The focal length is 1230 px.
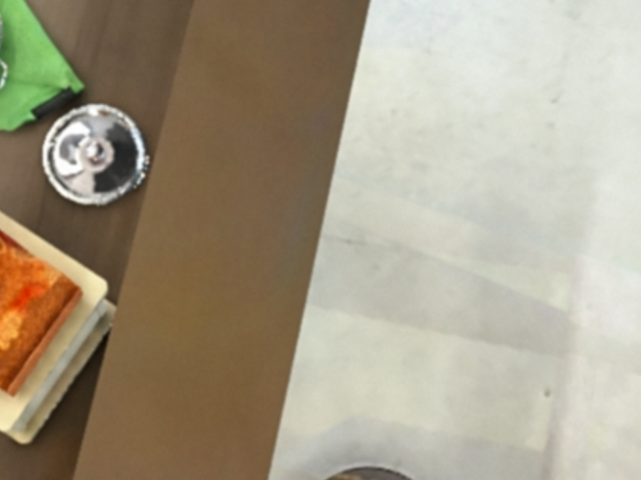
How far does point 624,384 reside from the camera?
73.06 inches

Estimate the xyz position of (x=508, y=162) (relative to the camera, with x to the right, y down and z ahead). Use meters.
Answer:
(0.288, -0.120, 1.922)

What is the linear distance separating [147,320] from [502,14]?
1.17 metres

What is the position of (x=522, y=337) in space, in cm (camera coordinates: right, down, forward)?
(29.8, 14.5, 185.9)

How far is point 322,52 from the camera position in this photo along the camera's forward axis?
1046mm

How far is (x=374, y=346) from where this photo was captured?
1.83 m

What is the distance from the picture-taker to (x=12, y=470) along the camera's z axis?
105.8cm

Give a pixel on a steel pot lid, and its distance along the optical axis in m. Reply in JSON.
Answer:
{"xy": [98, 159], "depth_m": 1.121}

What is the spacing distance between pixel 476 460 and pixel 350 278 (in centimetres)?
32.3

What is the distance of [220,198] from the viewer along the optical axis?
39.56 inches

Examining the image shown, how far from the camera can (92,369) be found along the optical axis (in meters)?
1.09

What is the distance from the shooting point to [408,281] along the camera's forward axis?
186.4 cm

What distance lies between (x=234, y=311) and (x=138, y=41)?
0.33 m

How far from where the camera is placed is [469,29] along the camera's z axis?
6.461 feet
